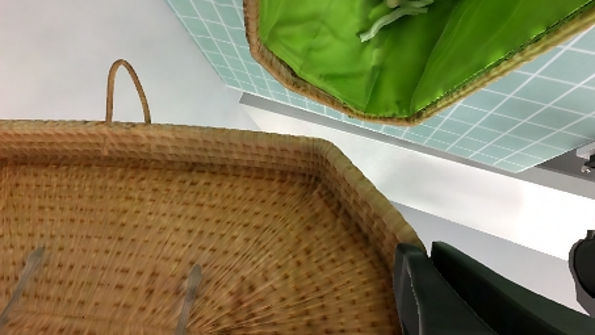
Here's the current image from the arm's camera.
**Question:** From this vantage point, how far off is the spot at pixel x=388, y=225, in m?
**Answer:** 0.125 meters

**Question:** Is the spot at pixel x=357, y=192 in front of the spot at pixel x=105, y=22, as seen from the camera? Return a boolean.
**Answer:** true

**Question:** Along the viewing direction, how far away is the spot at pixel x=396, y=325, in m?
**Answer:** 0.129 meters

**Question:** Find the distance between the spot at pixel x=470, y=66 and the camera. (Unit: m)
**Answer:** 0.172 meters

